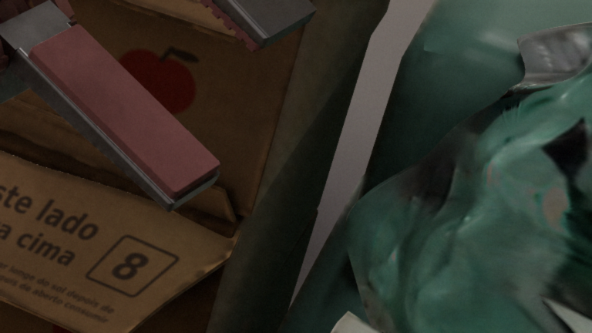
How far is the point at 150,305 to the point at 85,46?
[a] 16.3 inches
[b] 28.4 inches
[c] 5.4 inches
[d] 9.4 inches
d

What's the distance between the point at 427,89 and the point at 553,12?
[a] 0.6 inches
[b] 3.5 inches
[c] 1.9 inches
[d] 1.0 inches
b

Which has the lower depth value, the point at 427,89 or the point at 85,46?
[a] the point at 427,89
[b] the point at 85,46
b

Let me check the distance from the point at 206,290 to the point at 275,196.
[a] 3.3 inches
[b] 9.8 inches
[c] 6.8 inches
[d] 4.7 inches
a

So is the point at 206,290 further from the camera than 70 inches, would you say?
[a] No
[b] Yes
a

